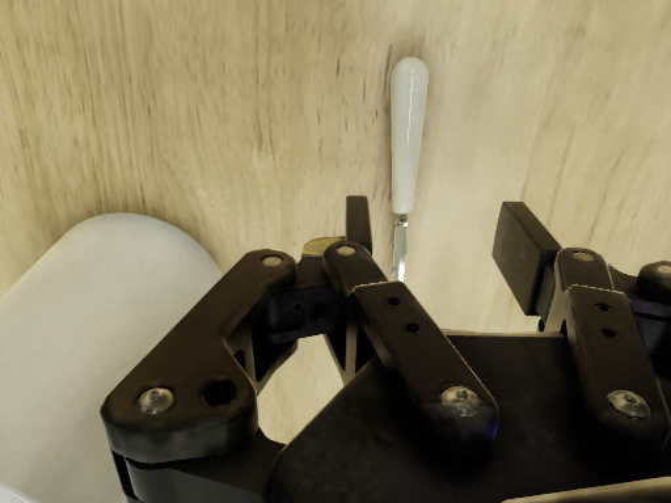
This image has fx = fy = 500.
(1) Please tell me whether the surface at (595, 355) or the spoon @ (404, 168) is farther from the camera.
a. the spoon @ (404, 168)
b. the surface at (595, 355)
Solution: a
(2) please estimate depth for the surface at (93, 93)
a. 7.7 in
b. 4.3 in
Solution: a
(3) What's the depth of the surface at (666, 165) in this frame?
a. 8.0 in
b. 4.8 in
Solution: a
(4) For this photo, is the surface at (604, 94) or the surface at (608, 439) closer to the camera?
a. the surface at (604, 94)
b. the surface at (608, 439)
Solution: b
